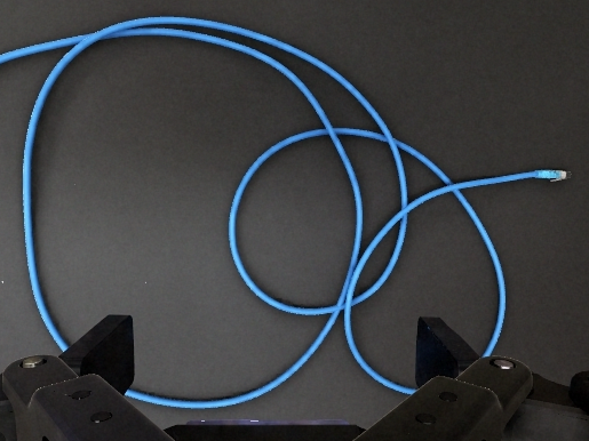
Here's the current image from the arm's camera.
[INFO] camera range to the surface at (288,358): 50.5 cm.
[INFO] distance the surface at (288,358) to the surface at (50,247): 25.1 cm.
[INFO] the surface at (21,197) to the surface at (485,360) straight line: 43.4 cm.
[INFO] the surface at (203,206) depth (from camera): 47.5 cm.
